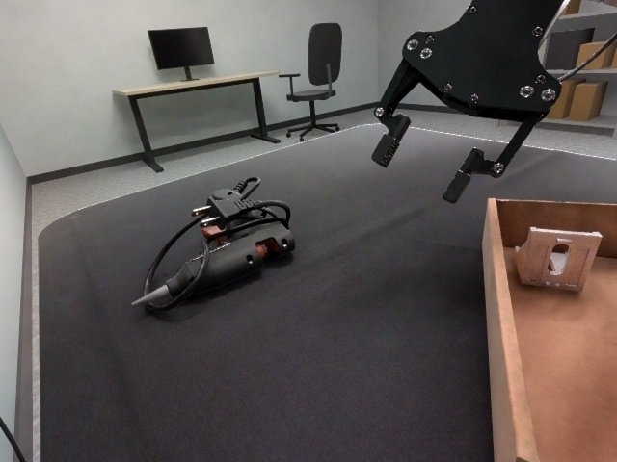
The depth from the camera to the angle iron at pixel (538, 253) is 21.7 centimeters.
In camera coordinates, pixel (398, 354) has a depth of 19.3 centimeters.
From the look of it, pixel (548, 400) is 15.8 centimeters from the camera.
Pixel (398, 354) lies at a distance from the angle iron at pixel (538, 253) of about 11.1 centimeters.
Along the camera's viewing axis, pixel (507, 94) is 19.0 centimeters out.
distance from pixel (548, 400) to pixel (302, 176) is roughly 36.9 centimeters
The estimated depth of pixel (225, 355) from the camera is 20.6 centimeters.
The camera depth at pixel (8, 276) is 143.3 centimeters.
